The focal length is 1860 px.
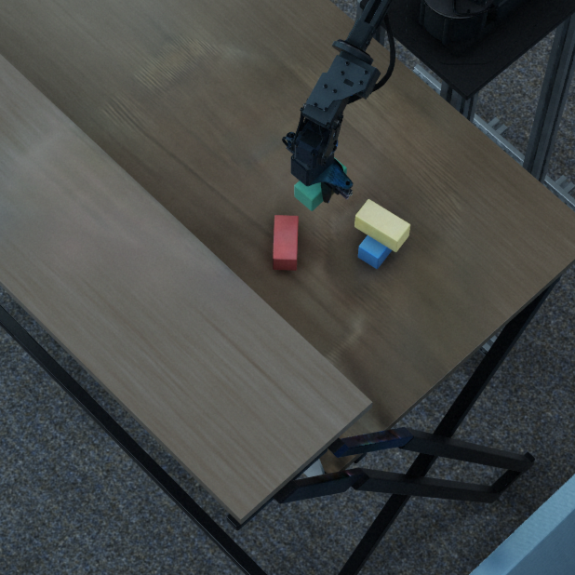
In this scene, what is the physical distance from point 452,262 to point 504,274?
2.56 inches

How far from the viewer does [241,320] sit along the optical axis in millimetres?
2098

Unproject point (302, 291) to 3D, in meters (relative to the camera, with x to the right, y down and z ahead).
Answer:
(0.019, 0.005, 2.262)

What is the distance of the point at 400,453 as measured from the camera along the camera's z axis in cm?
296.2

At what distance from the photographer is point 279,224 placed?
89.37 inches

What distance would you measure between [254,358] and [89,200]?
0.914 feet

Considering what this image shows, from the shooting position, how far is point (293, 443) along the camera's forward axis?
2.03 m

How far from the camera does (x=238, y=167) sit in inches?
92.11

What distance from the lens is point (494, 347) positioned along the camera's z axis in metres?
2.37

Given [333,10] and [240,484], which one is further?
[333,10]

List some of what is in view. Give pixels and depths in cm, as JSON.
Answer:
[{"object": "red block", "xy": [287, 258], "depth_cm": 224.9}, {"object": "yellow block", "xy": [382, 225], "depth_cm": 223.8}]

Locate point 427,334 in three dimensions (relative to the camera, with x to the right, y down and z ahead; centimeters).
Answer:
(16.9, 5.7, 223.8)

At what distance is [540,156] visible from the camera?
288.8 cm

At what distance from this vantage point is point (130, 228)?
214.9 cm

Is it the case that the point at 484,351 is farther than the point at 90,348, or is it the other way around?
the point at 484,351

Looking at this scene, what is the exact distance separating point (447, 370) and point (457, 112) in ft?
1.19

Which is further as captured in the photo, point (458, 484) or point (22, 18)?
point (458, 484)

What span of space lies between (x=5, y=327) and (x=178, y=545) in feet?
1.44
